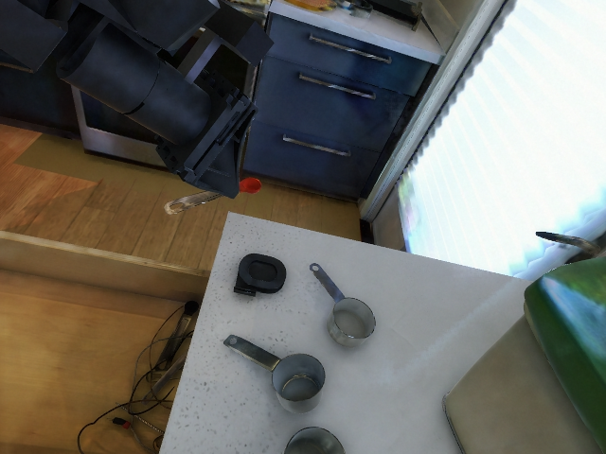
Prompt: Depth reading at the drawer at pixel (329, 47)? [cm]
Response: 141.4

Prompt: Depth reading at the measuring spoon at pixel (193, 200)? [cm]
Response: 40.5

Prompt: Depth reading at the small steel measuring cup at pixel (353, 317)? [cm]
Response: 47.8

Prompt: Depth reading at pixel (421, 52)? [cm]
Response: 141.2

Prompt: Depth reading at pixel (241, 448)? [cm]
Response: 34.5

Prompt: Depth reading at pixel (68, 88)? [cm]
Response: 156.1

Prompt: What's the distance from my viewpoint to pixel (133, 2)? [cm]
Response: 23.4

Prompt: Could you work out the distance between pixel (152, 26) and the measuring spoon at pixel (193, 200)? [cm]
Response: 19.6

